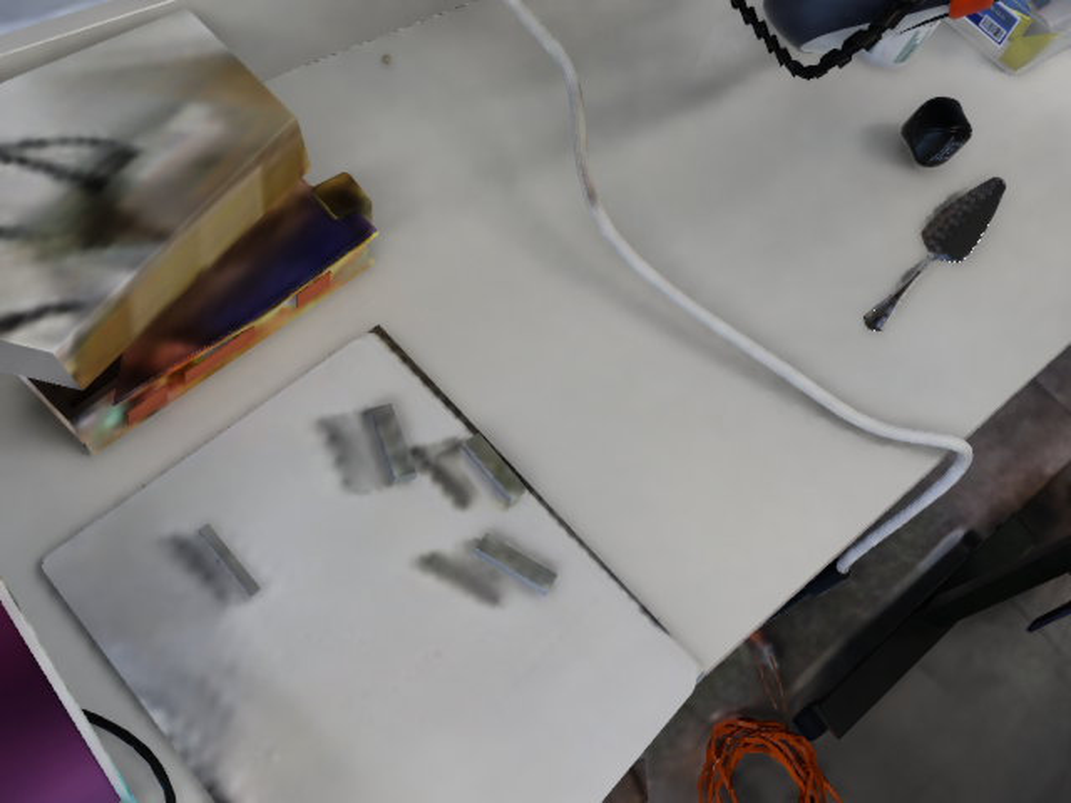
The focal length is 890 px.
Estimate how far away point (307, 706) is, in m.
0.531
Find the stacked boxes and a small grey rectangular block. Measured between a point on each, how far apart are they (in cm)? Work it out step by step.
Stacked boxes: pixel (268, 271), depth ≈ 62.2 cm
Small grey rectangular block: pixel (392, 439), depth ≈ 61.0 cm
Difference across the image ≈ 14.5 cm
Depth difference = 62.2 - 61.0 = 1.2 cm
Distance = √(difference across the image² + depth difference²) = √(14.5² + 1.2²) = 14.5 cm
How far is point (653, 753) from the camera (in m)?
1.397
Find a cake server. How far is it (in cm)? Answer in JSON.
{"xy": [958, 221], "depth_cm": 82.0}
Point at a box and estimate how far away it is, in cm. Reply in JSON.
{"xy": [106, 193], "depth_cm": 56.7}
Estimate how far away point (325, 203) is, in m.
0.655
